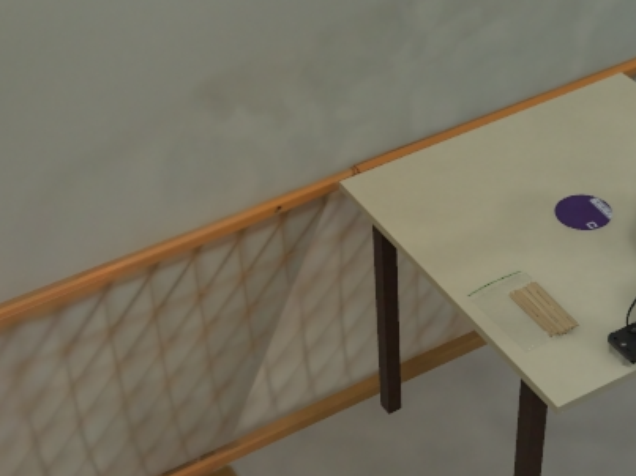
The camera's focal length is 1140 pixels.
1. What is the distance between the camera and the clear zip bag located at x=537, y=311, in metres? Leave out the unit.
2.20
2. Need depth of the purple round sticker located at x=583, y=208 from the camera. Give it in metres. Leave out the unit.
2.44
3. The point at x=344, y=185 from the point at x=584, y=219, distance, in metres? Leave out the unit.
0.53
4. What distance separates the point at x=527, y=109 from the camera, in metres? Leave out the unit.
2.74
5. Need depth of the point at x=390, y=284 from the camera. Give it in metres. Leave out the unit.
2.71
